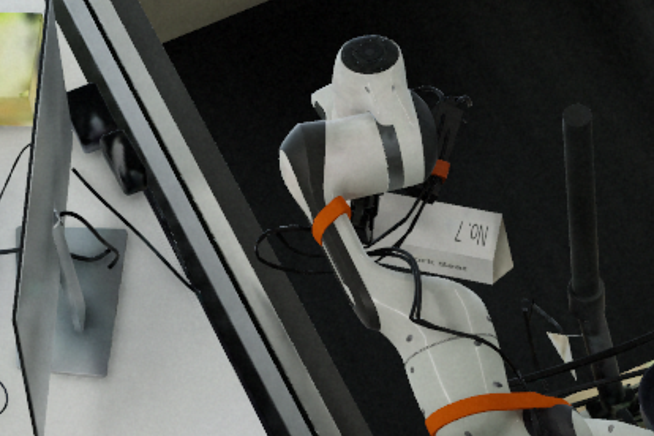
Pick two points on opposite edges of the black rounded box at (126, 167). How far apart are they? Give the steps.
Real size ~ 9.6 cm
Edges: (108, 134), (140, 190)
Apparent size = sqrt((140 - 108)**2 + (190 - 134)**2) = 64 px
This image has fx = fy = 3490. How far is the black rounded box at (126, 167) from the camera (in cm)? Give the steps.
Depth = focal length * real size / apparent size = 3490 * 9.6 / 64 = 523.5 cm
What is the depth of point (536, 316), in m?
5.805
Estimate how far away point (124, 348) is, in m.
4.955
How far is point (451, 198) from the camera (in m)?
5.965
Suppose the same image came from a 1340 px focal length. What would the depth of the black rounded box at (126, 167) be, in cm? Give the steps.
Depth = focal length * real size / apparent size = 1340 * 9.6 / 64 = 201.0 cm
